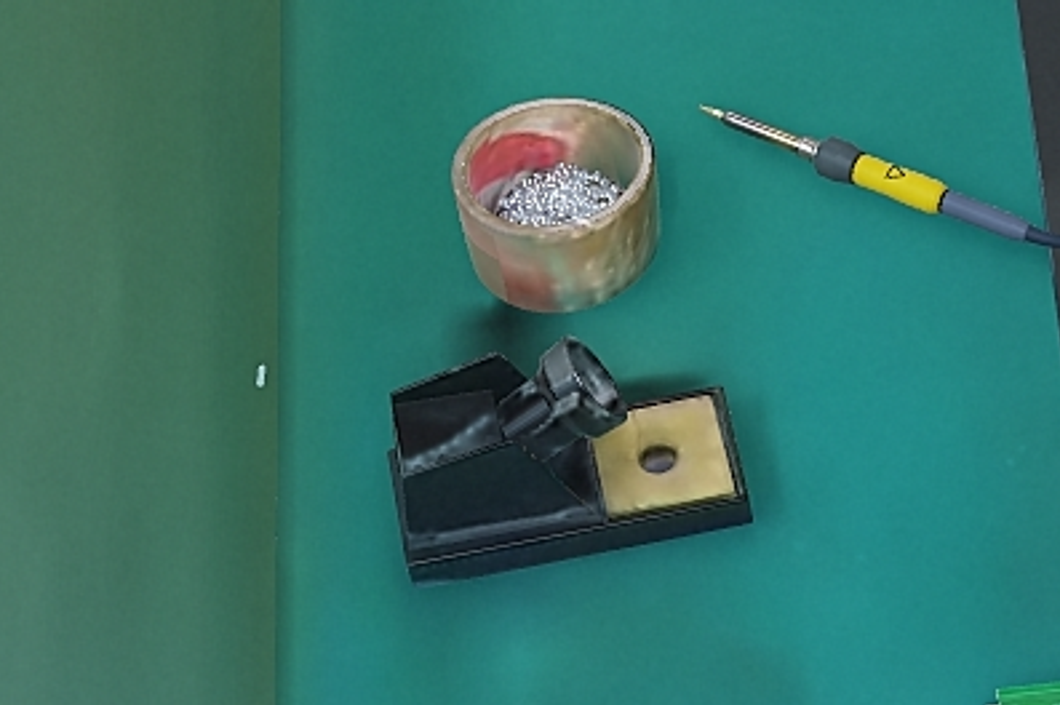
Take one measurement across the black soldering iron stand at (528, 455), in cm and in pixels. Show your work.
True size: about 15.3 cm
Edges: (392, 482), (729, 416)
Size in the image = sqrt((729 - 392)^2 + (482 - 416)^2) = 343 px
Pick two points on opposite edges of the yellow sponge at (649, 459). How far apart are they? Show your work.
True size: about 5.6 cm
Edges: (598, 470), (723, 445)
Size in the image = sqrt((723 - 598)^2 + (470 - 445)^2) = 127 px
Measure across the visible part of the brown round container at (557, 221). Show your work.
True size: about 10.0 cm
Edges: (548, 98), (565, 311)
Size in the image = sqrt((565 - 548)^2 + (311 - 98)^2) = 214 px
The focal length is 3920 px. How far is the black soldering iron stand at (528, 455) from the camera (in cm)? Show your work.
Depth = focal length * true size / size in the image = 3920 * 15.3 / 343 = 174.9 cm
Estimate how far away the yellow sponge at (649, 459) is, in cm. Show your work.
Depth = focal length * true size / size in the image = 3920 * 5.6 / 127 = 172.9 cm
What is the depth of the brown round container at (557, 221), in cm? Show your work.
Depth = focal length * true size / size in the image = 3920 * 10.0 / 214 = 183.2 cm
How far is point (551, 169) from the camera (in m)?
1.82
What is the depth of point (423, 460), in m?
1.68
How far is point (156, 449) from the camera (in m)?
1.78
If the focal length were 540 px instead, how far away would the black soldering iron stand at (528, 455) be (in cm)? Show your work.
Depth = focal length * true size / size in the image = 540 * 15.3 / 343 = 24.1 cm
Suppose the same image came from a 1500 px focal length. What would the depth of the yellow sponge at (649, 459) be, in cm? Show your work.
Depth = focal length * true size / size in the image = 1500 * 5.6 / 127 = 66.1 cm
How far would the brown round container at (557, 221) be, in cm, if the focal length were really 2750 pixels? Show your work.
Depth = focal length * true size / size in the image = 2750 * 10.0 / 214 = 128.5 cm
